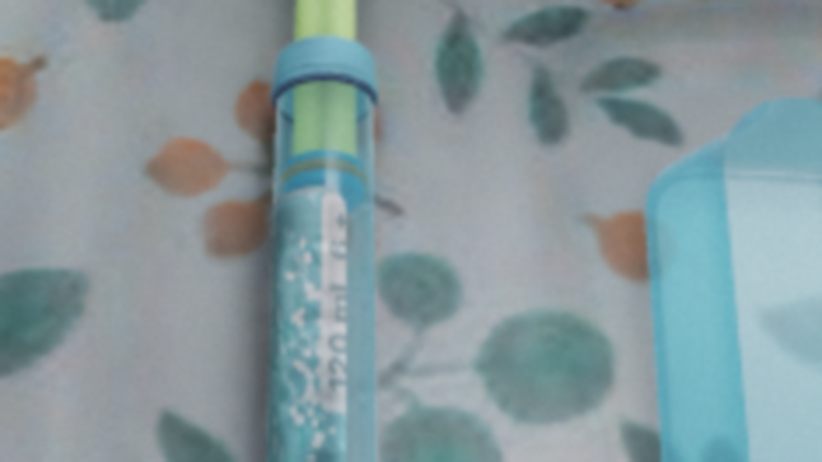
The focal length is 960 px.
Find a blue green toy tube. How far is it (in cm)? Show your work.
Position in the image: (337, 372)
Edge pixels: (269, 283), (373, 283)
Apparent size = 373 - 269 = 104 px
True size ≈ 2.6 cm
Depth = focal length * true size / apparent size = 960 * 2.6 / 104 = 24.0 cm
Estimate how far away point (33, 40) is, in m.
0.294
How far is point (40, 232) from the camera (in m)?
0.272
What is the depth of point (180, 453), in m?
0.251
